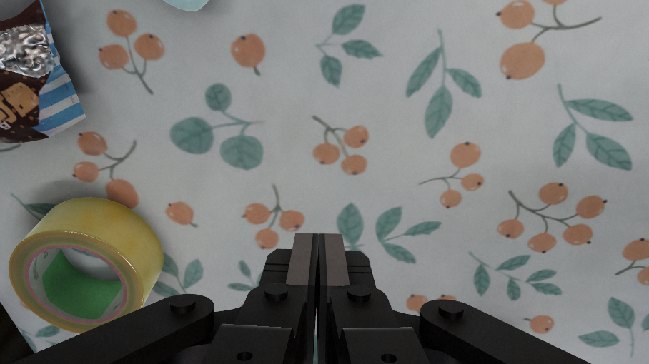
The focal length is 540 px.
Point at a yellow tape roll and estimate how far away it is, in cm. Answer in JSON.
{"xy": [98, 305], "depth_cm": 44.6}
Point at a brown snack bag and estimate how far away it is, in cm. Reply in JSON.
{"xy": [43, 103], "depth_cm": 35.3}
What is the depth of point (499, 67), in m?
0.361
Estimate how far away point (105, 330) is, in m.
0.097
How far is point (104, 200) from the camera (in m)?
0.429
